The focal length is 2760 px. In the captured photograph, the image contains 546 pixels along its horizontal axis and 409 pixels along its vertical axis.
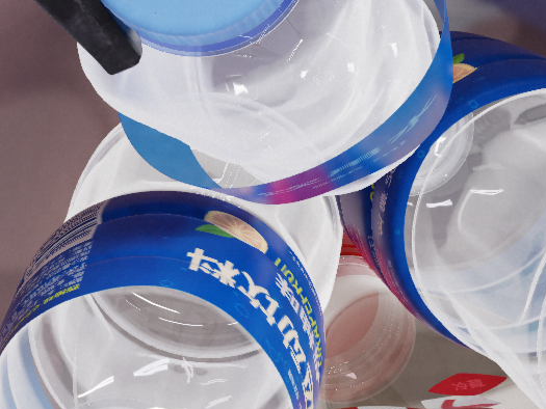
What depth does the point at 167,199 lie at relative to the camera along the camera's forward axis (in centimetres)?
55.4

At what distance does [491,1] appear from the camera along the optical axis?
64.9 centimetres

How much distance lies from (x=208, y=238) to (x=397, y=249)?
0.248 ft

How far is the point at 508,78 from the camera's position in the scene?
0.599 m

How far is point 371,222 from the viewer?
615 millimetres

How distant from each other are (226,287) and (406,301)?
0.100 metres

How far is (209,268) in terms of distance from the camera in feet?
1.711

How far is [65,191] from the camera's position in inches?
25.65

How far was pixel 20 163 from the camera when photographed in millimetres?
589

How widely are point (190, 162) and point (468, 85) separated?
0.082 meters

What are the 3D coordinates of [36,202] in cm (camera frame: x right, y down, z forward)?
(-5.3, 0.0, 62.3)

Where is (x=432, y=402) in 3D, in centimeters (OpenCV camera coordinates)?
(3.5, 4.4, 61.3)

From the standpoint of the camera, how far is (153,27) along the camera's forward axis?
0.380 m

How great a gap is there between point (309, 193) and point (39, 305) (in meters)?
0.063

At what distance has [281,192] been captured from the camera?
52.2 centimetres

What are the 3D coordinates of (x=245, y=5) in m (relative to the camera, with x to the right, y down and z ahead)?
(-0.004, -0.027, 0.379)
